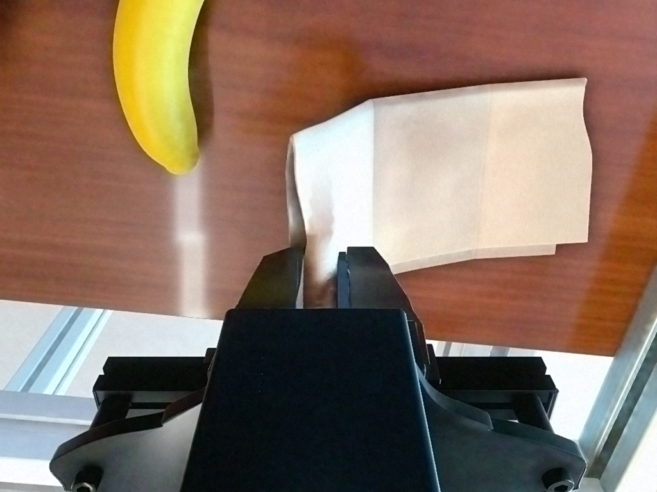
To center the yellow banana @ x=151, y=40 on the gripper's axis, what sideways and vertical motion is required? 4.7 centimetres to the left; 6.2 centimetres up
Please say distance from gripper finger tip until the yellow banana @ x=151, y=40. roughly 8.4 centimetres
